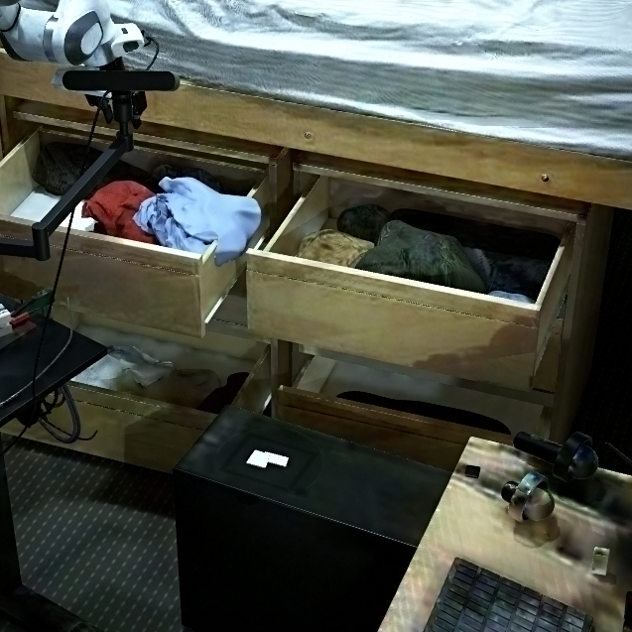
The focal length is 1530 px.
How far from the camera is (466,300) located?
3.007 metres

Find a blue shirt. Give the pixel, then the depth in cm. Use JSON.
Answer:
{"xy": [196, 212], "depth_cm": 328.9}

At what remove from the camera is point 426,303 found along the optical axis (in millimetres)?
3049

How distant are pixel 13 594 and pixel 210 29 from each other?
4.187 ft

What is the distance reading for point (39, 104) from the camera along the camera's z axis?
359.5 cm

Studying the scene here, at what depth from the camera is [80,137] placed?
3591 mm

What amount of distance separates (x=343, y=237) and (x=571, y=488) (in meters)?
1.001

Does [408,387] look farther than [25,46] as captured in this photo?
Yes

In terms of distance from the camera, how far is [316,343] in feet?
10.488

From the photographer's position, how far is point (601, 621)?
89.89 inches

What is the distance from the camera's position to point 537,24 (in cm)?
306.2

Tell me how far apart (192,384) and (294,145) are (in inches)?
32.29

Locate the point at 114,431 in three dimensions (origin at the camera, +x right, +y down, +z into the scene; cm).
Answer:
(-47.4, 27.1, 361.4)

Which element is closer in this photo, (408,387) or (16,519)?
(16,519)

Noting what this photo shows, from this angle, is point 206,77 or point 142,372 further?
point 142,372

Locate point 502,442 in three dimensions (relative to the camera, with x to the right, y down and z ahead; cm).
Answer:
(41.7, 28.2, 343.4)

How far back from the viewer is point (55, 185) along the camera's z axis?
360.7 centimetres

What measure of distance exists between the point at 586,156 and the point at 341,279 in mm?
546
